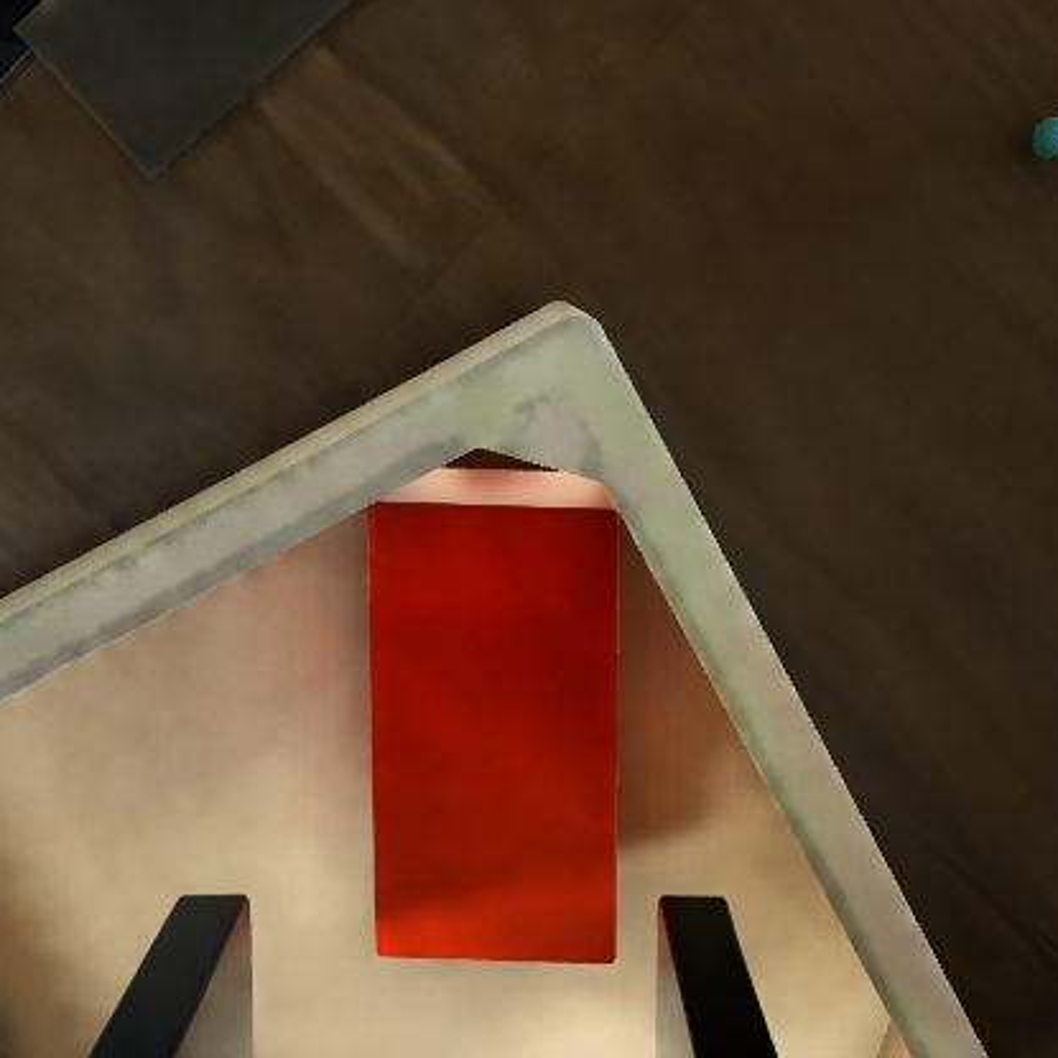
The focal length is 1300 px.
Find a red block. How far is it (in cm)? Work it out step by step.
Pixel: (455, 771)
Opposite edges: (493, 469), (493, 960)
Span in pixels = 960 - 469 = 491 px
Physical span ≈ 6.0 cm
Depth = focal length × physical span / span in pixels = 1300 × 6.0 / 491 = 15.9 cm
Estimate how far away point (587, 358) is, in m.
0.12
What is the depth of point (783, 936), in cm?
19.0
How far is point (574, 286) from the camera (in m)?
0.18
